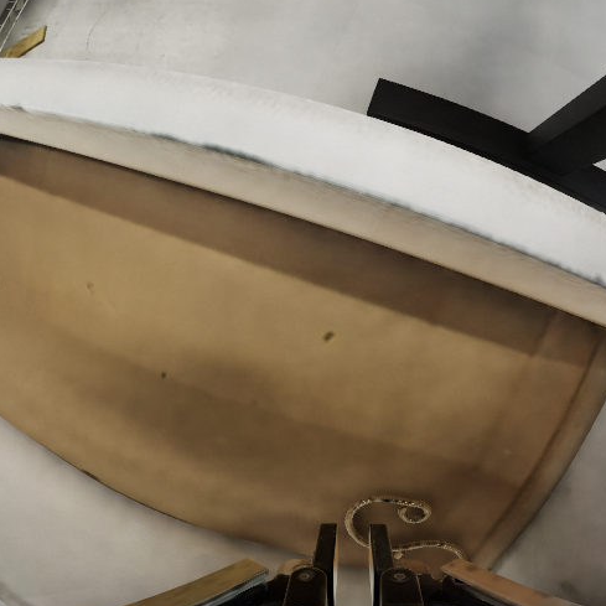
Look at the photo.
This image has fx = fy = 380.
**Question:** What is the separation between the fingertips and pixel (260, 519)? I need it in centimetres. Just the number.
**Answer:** 4.5

